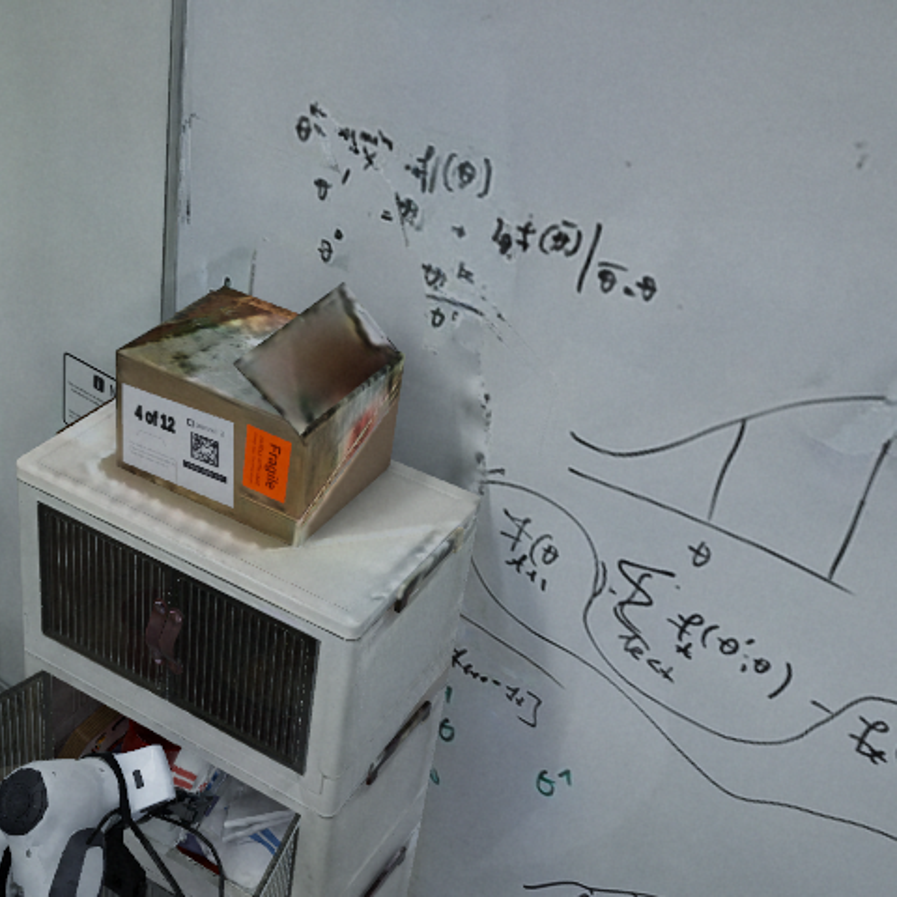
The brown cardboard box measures 1.1 ft across.
